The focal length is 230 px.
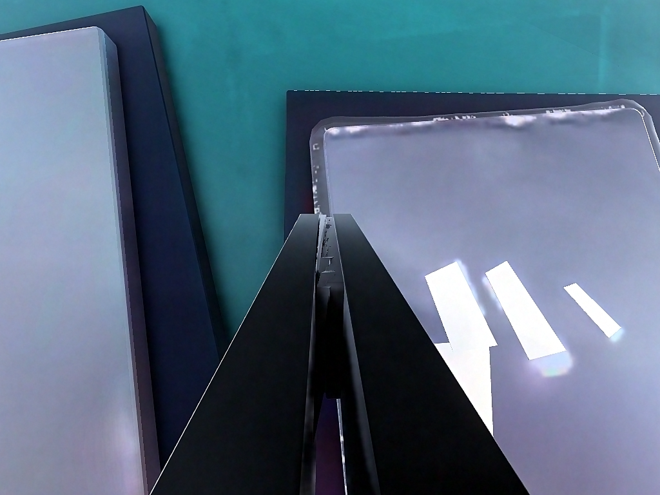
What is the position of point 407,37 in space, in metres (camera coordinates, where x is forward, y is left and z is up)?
(0.201, -0.068, 0.187)

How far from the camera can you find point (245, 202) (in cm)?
17.5

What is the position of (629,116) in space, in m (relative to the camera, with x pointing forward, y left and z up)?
(0.154, -0.204, 0.089)

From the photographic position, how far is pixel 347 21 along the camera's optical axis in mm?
202

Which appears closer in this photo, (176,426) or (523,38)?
(176,426)

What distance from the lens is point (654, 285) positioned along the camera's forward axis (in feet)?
0.450

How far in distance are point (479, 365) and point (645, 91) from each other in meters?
0.290

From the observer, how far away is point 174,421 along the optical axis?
137 millimetres

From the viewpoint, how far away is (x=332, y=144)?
0.146 meters

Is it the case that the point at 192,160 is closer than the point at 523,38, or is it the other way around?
the point at 192,160

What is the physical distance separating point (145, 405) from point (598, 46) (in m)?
0.451

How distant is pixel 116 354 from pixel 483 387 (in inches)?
8.20

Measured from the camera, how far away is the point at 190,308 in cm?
14.7

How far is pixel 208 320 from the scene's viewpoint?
0.146 m

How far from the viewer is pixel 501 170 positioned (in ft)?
0.479

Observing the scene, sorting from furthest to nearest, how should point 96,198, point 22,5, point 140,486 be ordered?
point 22,5, point 96,198, point 140,486

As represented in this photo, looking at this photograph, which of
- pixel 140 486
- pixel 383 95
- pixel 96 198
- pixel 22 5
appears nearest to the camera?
pixel 140 486

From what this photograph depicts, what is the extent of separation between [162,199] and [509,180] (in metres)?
0.232

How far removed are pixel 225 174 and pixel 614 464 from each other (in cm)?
29.8

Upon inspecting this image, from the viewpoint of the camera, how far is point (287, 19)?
0.201m

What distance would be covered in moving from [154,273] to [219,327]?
5.6 cm

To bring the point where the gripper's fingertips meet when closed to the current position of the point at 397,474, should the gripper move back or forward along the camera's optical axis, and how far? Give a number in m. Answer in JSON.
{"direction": "back", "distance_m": 0.069}

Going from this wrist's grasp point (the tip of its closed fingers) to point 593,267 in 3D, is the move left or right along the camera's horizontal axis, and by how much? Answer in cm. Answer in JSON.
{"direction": "right", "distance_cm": 16.2}

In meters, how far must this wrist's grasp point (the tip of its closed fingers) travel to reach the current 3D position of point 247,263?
0.104

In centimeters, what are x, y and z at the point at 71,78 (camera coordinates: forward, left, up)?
(15.5, 17.7, 11.6)

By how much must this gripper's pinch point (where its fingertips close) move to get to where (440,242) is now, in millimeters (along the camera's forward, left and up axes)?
(55, -69, 5)

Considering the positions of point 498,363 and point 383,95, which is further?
point 383,95
